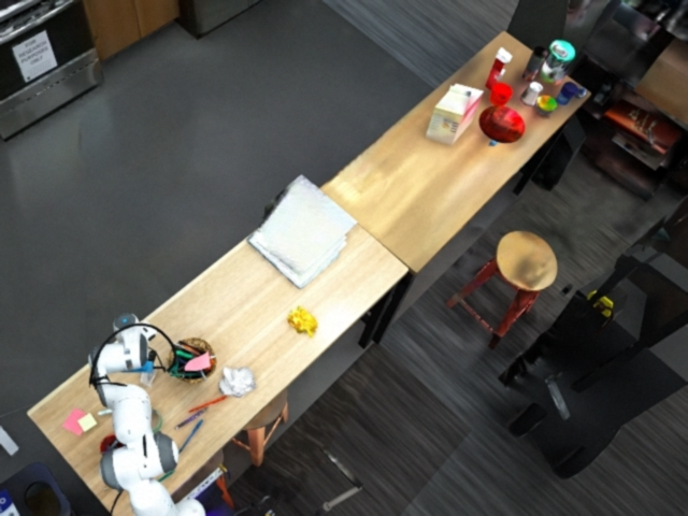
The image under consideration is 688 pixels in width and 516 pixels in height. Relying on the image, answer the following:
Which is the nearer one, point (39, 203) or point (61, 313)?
point (61, 313)

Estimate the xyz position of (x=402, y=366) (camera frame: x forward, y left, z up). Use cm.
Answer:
(377.5, -33.0, -60.9)

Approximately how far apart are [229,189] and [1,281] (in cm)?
138.5

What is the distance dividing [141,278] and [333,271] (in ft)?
4.740

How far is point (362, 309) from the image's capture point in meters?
2.837

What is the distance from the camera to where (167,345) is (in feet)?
8.713

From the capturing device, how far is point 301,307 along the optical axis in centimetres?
280.1

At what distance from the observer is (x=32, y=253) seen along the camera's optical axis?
3.809 m

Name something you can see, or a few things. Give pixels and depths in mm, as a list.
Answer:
- carton [460,102]: 3111 mm
- stool [515,266]: 3367 mm

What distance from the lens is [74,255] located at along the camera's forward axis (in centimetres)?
383.6

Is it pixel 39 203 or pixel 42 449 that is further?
pixel 39 203

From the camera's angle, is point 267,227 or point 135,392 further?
point 267,227

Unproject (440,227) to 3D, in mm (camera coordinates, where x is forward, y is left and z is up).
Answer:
(3068, -441, 140)

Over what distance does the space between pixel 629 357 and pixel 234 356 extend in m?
1.531

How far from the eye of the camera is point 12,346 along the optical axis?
3.551 m

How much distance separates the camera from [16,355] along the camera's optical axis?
353.4 cm

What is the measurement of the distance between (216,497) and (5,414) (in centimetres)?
152.0

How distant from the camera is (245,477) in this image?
3.394 metres
